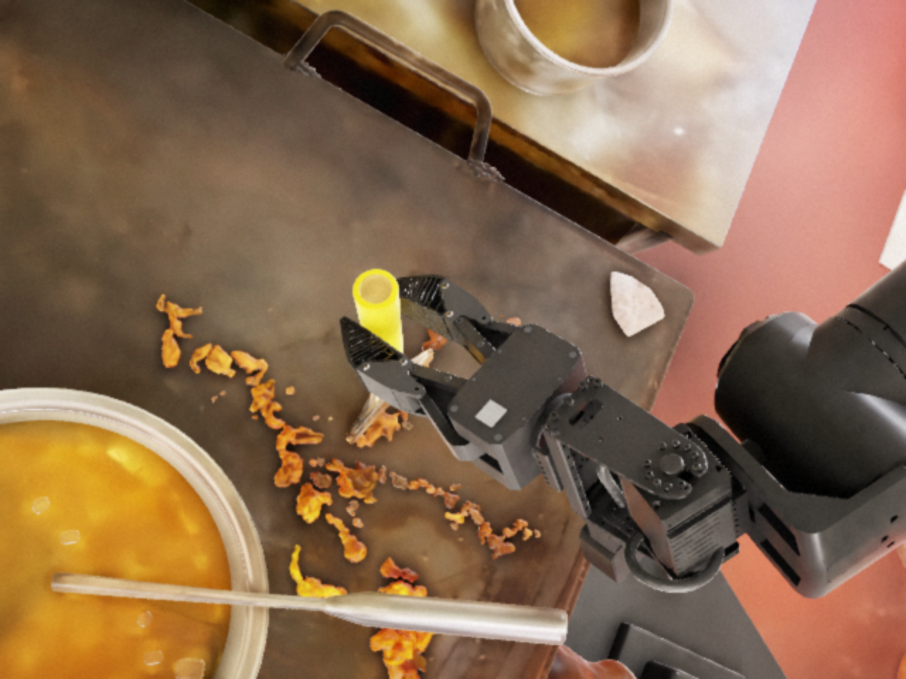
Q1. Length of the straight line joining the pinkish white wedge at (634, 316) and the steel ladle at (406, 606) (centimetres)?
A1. 36.9cm.

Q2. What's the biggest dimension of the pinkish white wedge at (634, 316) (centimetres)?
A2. 5.7cm.

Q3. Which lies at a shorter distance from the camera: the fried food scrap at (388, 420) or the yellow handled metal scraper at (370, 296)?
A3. The yellow handled metal scraper.

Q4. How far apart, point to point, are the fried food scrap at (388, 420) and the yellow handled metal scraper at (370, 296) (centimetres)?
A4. 20.3cm.

